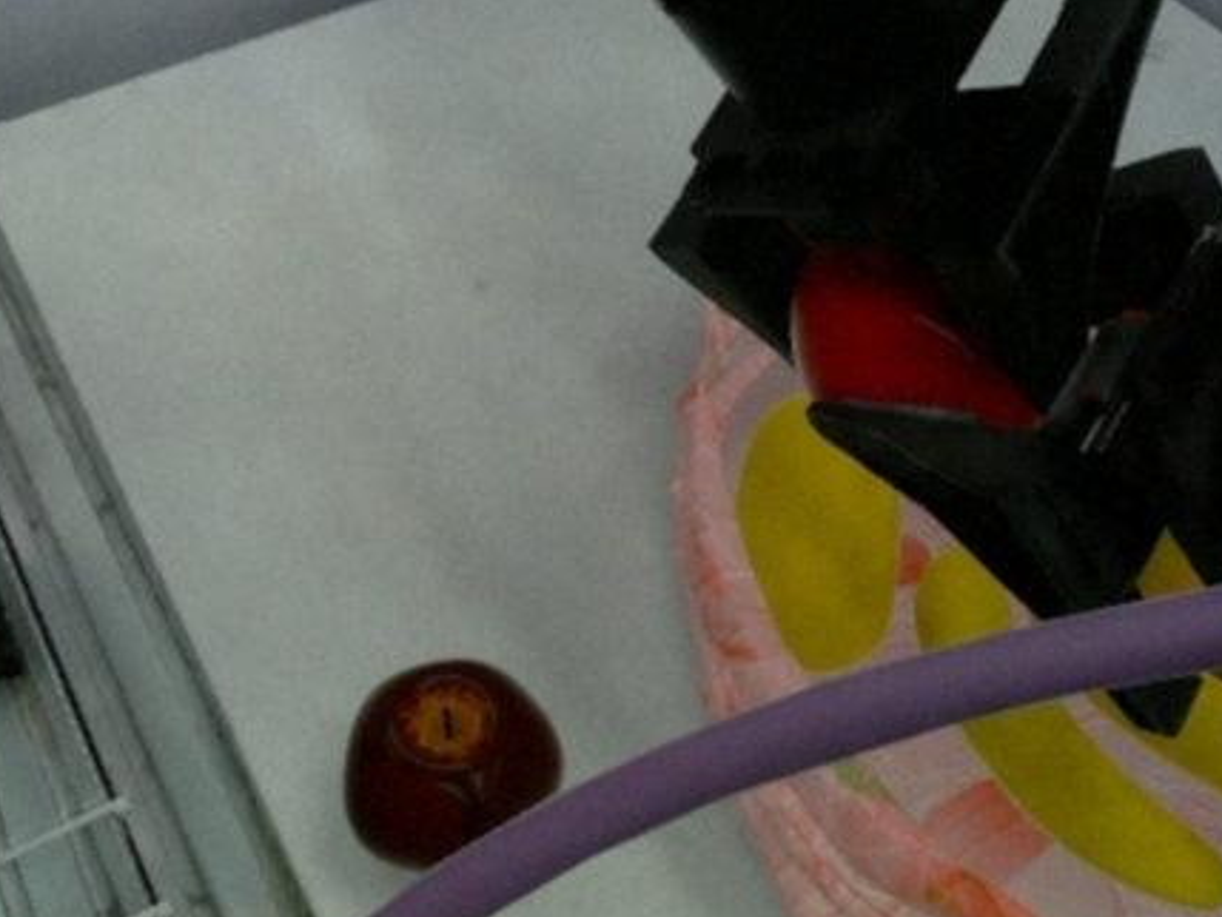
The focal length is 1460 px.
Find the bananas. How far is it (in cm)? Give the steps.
Pixel: (1089, 818)
Edge pixels: (1060, 845), (1127, 776)
Span in the image = √((1127 − 1060)² + (845 − 776)²) = 96 px
True span ≈ 3.5 cm
Distance from the camera = focal length × true span ÷ span in the image = 1460 × 3.5 ÷ 96 = 53.2 cm
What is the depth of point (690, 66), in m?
0.874
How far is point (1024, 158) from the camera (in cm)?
35.1
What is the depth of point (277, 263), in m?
0.773
